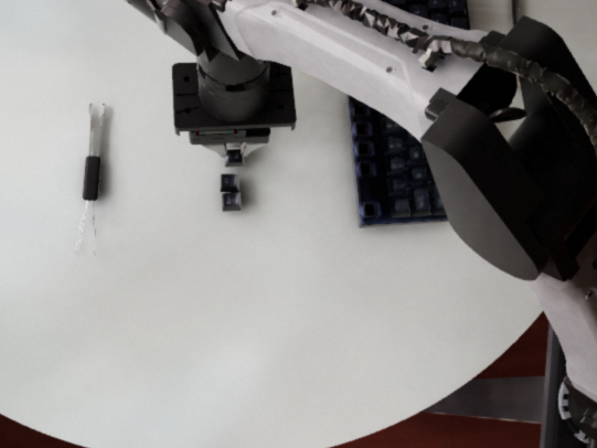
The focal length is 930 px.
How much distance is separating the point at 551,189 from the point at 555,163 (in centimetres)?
1.5

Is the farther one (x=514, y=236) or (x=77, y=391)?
(x=77, y=391)

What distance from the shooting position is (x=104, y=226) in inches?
33.26

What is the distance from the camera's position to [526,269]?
53.4 cm

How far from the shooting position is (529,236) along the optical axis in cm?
51.1

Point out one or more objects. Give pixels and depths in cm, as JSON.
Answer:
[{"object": "keycap puller", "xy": [93, 161], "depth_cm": 84.4}]

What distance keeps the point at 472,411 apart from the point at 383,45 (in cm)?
71.8

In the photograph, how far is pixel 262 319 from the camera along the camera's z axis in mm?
843

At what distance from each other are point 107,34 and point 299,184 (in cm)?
23.2

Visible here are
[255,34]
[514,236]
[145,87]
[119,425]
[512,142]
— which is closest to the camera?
[514,236]

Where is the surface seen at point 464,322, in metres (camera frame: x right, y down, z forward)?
(0.152, 0.091, 0.859)

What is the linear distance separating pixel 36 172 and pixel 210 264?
0.18 metres

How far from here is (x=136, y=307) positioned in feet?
2.74

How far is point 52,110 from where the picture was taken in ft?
2.82

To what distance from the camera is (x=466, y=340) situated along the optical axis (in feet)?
2.81

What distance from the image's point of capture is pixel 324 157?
875 mm

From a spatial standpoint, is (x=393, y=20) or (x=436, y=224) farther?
(x=436, y=224)

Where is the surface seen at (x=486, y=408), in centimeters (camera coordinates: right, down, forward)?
(21.8, 21.4, 108.7)
